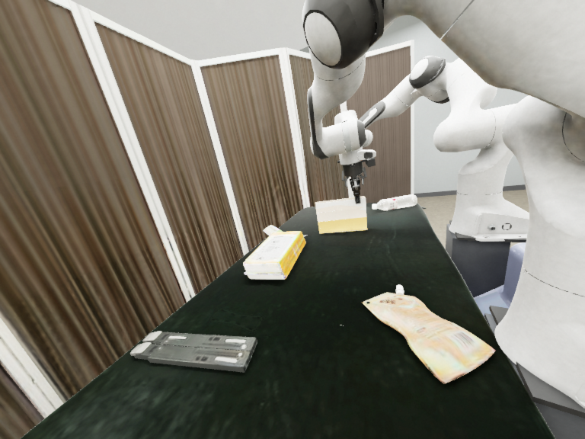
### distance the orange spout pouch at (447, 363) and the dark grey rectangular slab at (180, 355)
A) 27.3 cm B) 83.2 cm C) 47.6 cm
C) 47.6 cm

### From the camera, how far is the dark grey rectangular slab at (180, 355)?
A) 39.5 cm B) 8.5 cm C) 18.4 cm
A) 39.5 cm

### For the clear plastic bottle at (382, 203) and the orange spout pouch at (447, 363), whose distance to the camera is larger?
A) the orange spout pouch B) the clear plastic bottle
B) the clear plastic bottle

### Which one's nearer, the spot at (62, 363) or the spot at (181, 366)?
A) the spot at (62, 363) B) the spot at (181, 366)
B) the spot at (181, 366)

